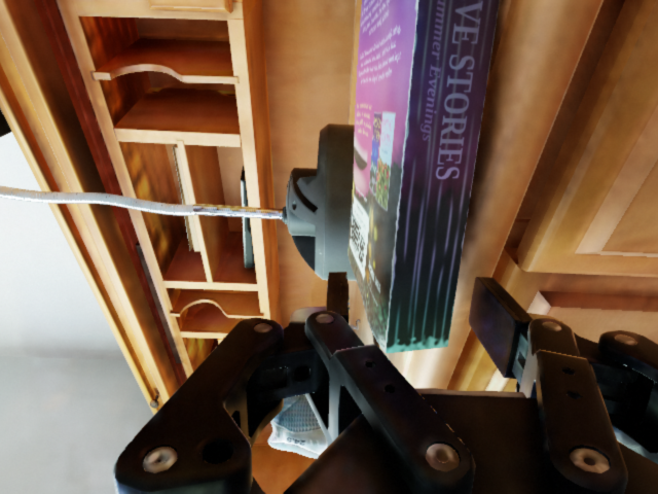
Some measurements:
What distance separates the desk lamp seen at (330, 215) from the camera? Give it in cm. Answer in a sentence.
Looking through the camera, the desk lamp seen at (330, 215) is about 36.8 cm away.
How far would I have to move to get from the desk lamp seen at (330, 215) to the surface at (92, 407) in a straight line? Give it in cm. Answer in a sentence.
Going straight from the desk lamp seen at (330, 215) to the surface at (92, 407) covers 104.4 cm.
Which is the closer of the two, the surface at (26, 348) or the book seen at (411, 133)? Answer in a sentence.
Looking at the surface at (26, 348) and the book seen at (411, 133), the camera sits closer to the book seen at (411, 133).
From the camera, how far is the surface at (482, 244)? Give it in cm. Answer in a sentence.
The range from the camera to the surface at (482, 244) is 16.1 cm.
